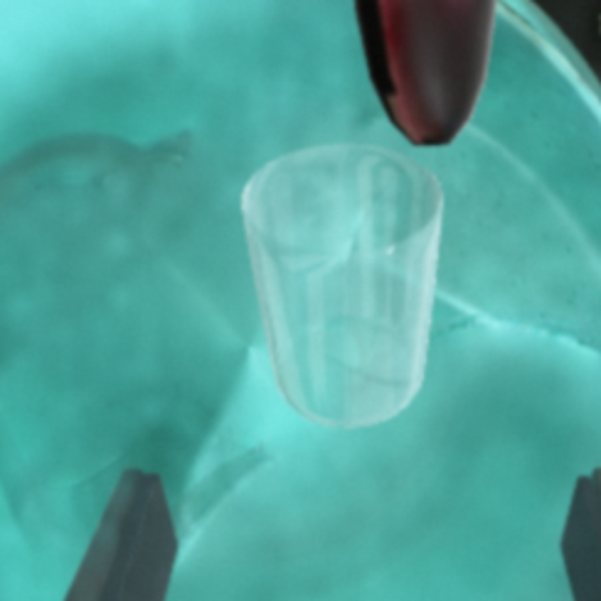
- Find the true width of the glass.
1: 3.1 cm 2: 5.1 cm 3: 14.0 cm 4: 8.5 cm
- 2
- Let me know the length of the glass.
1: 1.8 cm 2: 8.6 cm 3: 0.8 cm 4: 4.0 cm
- 2
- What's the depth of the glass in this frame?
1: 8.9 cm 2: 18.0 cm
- 2
